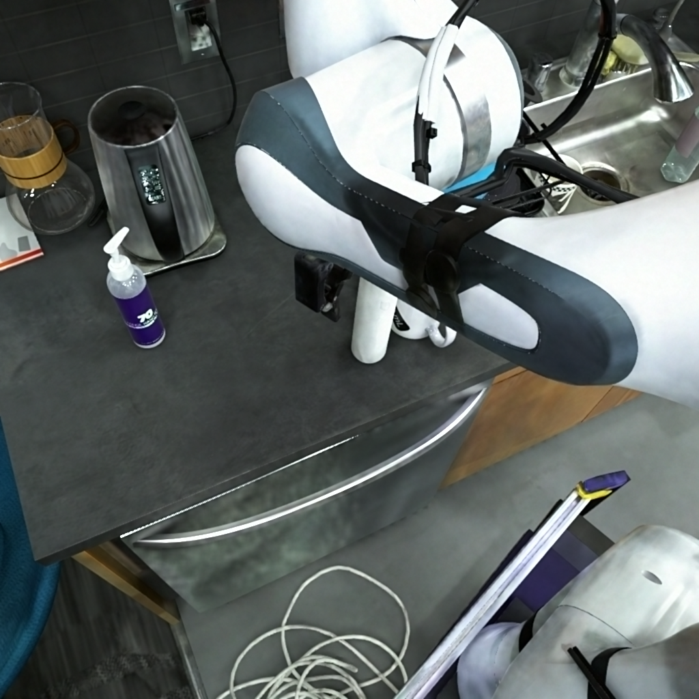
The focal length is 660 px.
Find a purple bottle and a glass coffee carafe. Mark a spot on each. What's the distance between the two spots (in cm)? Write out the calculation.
Purple bottle: at (141, 322), depth ≈ 89.9 cm
Glass coffee carafe: at (31, 147), depth ≈ 91.9 cm
Difference in the image plane ≈ 29.3 cm
Depth difference = 91.9 - 89.9 = 2.0 cm
Distance = sqrt(difference in the image plane^2 + depth difference^2) = sqrt(29.3^2 + 2.0^2) = 29.4 cm
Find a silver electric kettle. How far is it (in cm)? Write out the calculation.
Location: (127, 125)
Opposite edges: (123, 84), (176, 262)
Span in pixels = sqrt((176 - 123)^2 + (262 - 84)^2) = 186 px
Real span ≈ 24.7 cm
Distance = focal length * real span / span in pixels = 660 * 24.7 / 186 = 87.6 cm
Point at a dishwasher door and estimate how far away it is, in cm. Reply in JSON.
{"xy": [321, 488], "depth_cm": 107.7}
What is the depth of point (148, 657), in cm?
153.9
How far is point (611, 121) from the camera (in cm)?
140.4
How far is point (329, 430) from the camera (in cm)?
91.1
